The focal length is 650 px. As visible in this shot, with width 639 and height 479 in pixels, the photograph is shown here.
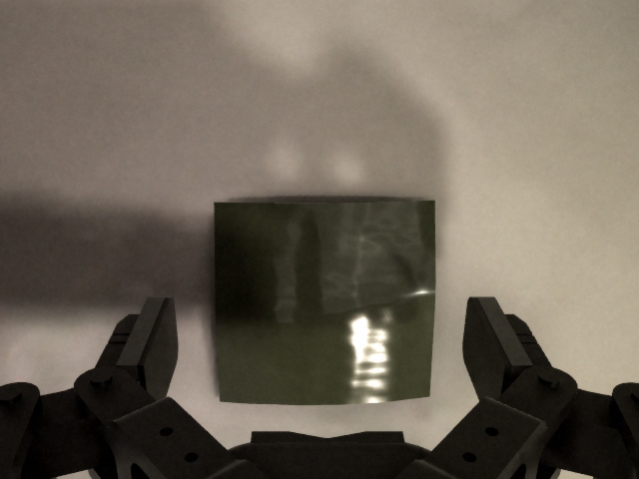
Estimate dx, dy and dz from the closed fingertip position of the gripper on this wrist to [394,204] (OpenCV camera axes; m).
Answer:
(0.024, -0.034, 0.011)

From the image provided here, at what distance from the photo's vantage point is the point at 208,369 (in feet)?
0.724

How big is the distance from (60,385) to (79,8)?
12.5 centimetres

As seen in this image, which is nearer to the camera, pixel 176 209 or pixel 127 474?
pixel 127 474

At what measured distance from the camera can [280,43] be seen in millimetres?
204

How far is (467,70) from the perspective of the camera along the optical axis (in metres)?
0.206

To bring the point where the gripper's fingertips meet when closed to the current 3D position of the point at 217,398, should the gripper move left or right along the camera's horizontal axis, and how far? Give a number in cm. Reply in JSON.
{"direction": "left", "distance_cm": 3.5}

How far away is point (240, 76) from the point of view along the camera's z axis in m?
0.205

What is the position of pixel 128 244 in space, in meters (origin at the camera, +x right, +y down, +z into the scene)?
(-0.063, 0.002, 0.213)

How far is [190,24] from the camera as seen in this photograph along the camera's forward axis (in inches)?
7.96

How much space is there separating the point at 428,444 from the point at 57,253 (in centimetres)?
14.2

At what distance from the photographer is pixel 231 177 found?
0.690ft

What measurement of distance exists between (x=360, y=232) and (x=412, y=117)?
4.1 centimetres

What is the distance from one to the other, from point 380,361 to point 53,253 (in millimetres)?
114

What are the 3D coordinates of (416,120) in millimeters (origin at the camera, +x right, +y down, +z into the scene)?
(31, -38, 209)

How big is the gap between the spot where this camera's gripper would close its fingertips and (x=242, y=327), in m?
0.029

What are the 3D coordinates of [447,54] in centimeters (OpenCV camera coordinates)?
(4.0, -5.8, 20.6)

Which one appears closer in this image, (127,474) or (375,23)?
(127,474)

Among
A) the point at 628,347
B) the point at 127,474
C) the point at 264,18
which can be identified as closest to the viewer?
the point at 127,474

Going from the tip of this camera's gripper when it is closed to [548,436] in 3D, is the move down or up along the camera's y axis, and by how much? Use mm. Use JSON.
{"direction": "down", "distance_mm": 18}

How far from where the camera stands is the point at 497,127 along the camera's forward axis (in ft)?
0.688

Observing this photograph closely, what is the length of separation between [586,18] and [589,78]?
0.018 m

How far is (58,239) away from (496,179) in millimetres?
145

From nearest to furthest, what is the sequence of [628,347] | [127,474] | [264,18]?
[127,474] < [264,18] < [628,347]

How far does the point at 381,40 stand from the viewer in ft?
0.670

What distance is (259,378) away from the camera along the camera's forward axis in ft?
0.704
